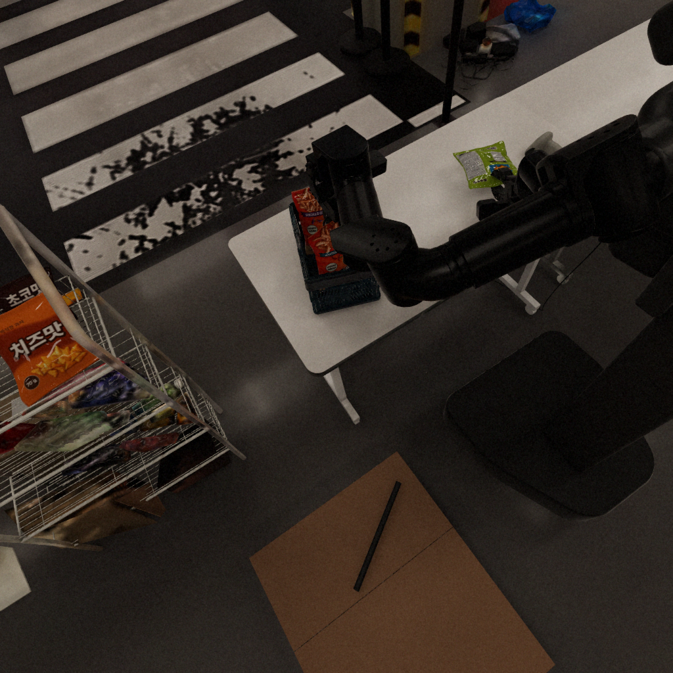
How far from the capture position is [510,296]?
2034mm

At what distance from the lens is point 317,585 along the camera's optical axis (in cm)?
146.3

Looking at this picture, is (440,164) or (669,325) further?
(440,164)

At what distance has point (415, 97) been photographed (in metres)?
2.87

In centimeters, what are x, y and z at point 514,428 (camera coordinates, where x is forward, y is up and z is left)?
(146.9, -32.4, -63.0)

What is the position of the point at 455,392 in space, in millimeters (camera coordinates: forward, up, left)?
(1571, -210, -451)

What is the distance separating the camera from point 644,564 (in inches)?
57.50

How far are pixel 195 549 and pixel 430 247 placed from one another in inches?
57.17

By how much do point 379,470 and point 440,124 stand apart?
223.5 cm

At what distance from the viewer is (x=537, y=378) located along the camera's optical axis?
1.55 m

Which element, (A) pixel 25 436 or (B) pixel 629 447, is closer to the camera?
(A) pixel 25 436

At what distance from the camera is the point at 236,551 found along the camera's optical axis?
1.63 metres

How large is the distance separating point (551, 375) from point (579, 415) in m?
0.38

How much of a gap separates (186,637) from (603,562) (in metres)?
1.52

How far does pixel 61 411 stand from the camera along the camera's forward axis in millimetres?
1241

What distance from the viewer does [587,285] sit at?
2.02 meters

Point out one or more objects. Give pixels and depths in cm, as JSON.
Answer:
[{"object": "white wire rack", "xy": [43, 281], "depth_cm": 86.3}, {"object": "snack packet", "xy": [64, 440], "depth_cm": 116.2}]

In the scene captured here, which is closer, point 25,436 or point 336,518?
point 25,436
